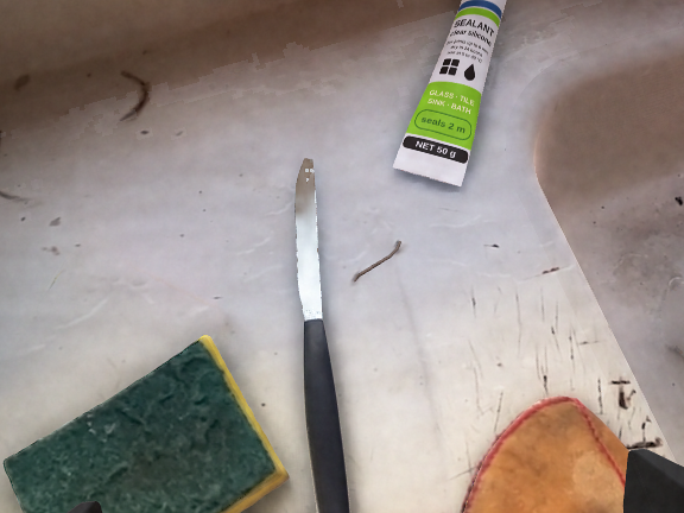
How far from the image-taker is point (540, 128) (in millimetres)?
392

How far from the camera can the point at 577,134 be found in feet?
1.418

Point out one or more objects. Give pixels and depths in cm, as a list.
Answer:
- serrated knife [330, 480]: 30.0 cm

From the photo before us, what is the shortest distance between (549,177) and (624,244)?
6.8cm

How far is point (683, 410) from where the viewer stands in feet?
1.350

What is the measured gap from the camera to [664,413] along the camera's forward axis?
41.0 centimetres

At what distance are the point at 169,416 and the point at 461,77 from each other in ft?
0.746

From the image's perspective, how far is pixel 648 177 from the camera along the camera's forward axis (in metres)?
0.468

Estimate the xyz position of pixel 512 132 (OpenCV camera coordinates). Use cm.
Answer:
(9.4, -6.9, 37.7)

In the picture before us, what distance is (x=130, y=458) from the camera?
298 millimetres

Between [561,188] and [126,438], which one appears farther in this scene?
[561,188]

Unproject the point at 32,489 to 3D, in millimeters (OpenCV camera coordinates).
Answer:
(-131, 99, 295)

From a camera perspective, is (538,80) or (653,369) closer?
(538,80)

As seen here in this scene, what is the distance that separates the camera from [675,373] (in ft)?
1.379

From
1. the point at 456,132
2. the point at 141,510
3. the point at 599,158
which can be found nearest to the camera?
the point at 141,510

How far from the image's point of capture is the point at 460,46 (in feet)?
1.228

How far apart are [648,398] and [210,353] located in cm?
27.0

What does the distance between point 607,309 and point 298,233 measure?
21.3 centimetres
